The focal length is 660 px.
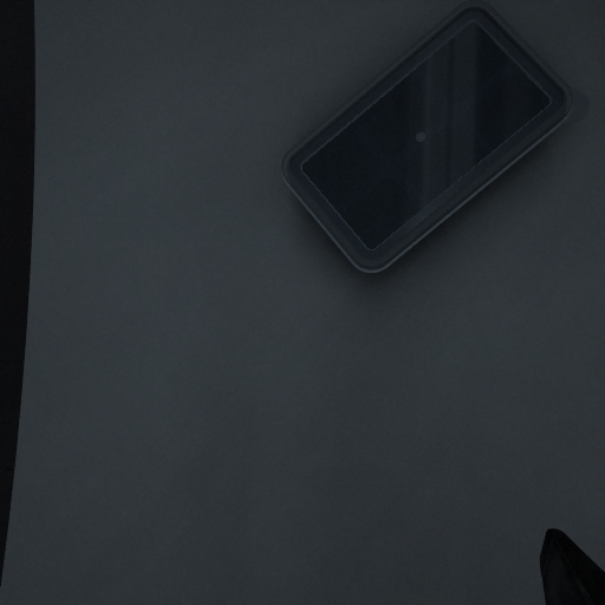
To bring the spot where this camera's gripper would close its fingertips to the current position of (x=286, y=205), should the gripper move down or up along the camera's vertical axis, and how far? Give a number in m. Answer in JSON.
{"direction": "up", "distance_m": 0.087}

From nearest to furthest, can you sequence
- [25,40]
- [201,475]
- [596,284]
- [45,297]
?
[596,284]
[201,475]
[45,297]
[25,40]

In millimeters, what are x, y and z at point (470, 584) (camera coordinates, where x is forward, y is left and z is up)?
(292, -75, -125)

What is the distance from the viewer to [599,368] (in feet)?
0.956

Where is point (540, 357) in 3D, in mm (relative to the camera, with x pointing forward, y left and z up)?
(296, -107, -25)

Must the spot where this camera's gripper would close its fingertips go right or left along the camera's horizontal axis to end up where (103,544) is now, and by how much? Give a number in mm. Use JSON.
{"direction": "left", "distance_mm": 91}

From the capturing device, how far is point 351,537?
303 millimetres

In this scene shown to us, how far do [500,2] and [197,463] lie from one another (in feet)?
0.871

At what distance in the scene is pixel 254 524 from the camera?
31.1cm

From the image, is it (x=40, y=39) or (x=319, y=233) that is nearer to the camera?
(x=319, y=233)

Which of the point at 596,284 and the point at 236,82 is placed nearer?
the point at 596,284

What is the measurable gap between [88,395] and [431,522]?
0.179 metres

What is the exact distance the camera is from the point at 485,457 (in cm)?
29.6

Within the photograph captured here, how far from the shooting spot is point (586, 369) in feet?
0.959

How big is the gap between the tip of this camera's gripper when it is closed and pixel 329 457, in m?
0.205

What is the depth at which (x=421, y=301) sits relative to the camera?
30.8 cm

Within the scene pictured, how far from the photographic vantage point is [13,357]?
0.840 meters

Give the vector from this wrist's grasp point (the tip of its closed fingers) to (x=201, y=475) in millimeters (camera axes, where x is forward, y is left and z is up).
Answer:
(211, 42, -45)

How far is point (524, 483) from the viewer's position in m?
0.292

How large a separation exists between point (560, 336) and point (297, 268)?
125 millimetres

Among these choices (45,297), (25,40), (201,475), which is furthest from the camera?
(25,40)

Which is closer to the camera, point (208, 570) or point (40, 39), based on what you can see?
point (208, 570)

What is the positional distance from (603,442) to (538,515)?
43 mm

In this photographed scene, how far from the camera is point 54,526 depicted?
0.329 metres

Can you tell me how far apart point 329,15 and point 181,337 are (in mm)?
177

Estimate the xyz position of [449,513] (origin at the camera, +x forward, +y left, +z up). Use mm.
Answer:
(296, -66, -95)

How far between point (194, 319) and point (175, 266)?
29 mm
